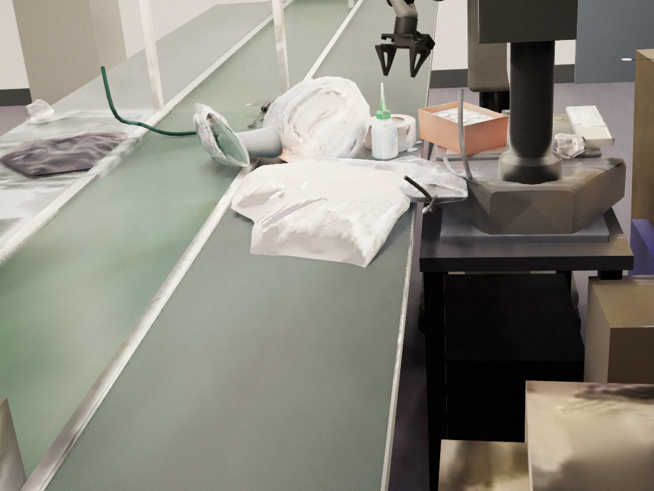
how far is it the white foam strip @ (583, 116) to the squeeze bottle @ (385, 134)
About 49 cm

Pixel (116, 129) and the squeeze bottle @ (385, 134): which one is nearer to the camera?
The squeeze bottle @ (385, 134)

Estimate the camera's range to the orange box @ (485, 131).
About 203 cm

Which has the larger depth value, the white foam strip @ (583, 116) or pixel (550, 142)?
The white foam strip @ (583, 116)

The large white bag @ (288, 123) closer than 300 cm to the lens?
Yes

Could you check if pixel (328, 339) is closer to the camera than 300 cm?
Yes

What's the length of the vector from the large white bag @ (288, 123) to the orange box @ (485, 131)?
About 45 cm

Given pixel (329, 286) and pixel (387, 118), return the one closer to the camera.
Pixel (329, 286)

